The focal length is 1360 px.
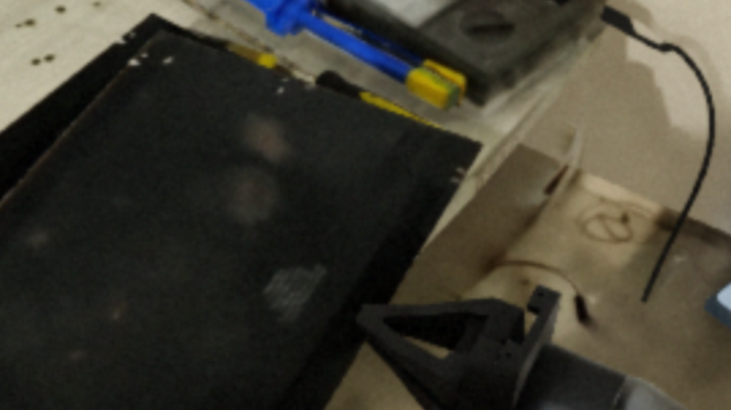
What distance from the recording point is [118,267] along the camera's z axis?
2.609 ft

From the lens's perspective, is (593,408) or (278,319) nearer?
(593,408)

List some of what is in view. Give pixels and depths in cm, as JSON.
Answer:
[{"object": "black cover plate", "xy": [207, 305], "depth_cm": 78.0}]

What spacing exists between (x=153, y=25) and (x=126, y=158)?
136 millimetres

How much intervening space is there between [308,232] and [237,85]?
0.457 ft

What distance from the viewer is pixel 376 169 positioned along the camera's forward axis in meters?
0.86

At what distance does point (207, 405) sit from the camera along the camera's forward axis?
2.407 feet

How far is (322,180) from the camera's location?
2.801ft

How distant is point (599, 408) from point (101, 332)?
0.893ft

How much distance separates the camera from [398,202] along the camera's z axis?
2.771 ft

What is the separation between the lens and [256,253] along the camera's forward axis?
2.655ft

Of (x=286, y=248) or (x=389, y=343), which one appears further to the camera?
(x=286, y=248)

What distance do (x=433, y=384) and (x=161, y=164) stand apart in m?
0.23

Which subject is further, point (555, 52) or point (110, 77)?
point (555, 52)

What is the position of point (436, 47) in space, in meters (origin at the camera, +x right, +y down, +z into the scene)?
(0.049, -0.112, 0.968)

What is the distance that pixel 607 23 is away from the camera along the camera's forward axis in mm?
1042

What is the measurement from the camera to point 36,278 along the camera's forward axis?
78.6cm

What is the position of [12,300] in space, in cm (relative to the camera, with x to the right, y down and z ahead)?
(-20.3, 5.5, 77.4)
